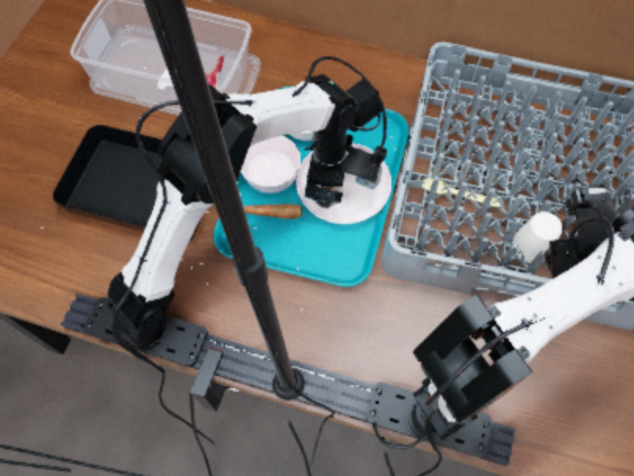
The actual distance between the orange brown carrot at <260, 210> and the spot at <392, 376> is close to 39.4 cm.
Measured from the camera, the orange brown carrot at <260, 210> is 115.5 cm away.
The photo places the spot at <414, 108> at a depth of 129.1 cm.
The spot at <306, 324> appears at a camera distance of 107.9 cm.
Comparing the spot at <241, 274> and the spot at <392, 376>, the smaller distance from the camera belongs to the spot at <241, 274>.
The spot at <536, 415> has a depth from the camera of 100.1 cm.
